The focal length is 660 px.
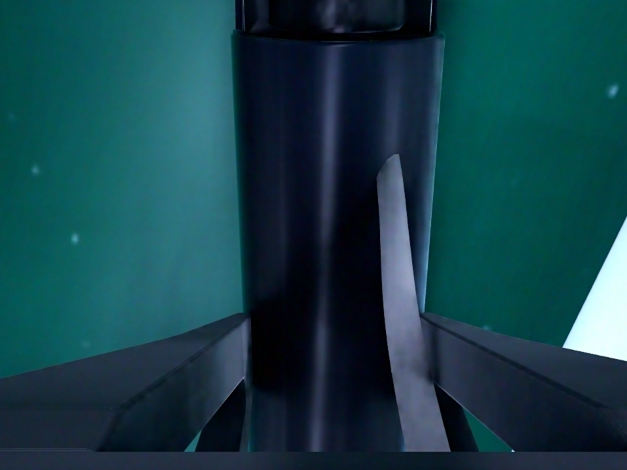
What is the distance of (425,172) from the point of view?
0.111 metres

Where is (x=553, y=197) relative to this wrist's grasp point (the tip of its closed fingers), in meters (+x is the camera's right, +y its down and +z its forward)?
(0.057, -0.031, 0.042)

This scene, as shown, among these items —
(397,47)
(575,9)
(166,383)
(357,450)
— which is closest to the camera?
(166,383)

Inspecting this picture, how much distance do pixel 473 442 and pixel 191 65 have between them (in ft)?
0.342

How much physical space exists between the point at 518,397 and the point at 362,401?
54mm

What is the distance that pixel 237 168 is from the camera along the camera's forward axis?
0.380 ft

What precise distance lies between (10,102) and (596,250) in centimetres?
15.3

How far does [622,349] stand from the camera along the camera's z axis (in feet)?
0.613

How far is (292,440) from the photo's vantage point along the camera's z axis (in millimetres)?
125

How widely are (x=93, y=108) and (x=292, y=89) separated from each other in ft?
0.264

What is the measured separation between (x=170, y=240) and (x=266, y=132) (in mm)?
79

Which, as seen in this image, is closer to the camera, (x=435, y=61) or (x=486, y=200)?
(x=435, y=61)

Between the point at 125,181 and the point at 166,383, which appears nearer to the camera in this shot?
the point at 166,383

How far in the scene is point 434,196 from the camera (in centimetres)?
17.0

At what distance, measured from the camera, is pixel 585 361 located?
0.072 m

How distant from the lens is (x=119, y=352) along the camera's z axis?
7.8 cm

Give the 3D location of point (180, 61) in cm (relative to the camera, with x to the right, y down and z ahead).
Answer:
(-3.1, -4.1, 15.7)

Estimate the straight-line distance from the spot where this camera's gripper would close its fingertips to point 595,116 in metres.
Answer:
0.088

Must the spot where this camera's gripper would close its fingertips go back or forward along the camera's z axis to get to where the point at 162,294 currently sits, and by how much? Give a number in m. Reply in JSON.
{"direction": "forward", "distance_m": 0.053}

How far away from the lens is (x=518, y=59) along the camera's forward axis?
6.15 inches

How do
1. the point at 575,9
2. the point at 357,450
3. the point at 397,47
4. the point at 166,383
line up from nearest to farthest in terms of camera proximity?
the point at 166,383, the point at 397,47, the point at 357,450, the point at 575,9

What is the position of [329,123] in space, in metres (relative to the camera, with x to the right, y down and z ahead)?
(0.002, -0.017, 0.100)

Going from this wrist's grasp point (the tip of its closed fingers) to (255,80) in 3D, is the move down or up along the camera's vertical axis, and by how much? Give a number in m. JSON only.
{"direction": "up", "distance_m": 0.045}

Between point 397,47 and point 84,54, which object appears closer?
point 397,47

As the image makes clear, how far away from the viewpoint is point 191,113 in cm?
16.2

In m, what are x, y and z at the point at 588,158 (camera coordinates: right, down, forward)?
(0.069, -0.019, 0.166)

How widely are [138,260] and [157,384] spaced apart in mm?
121
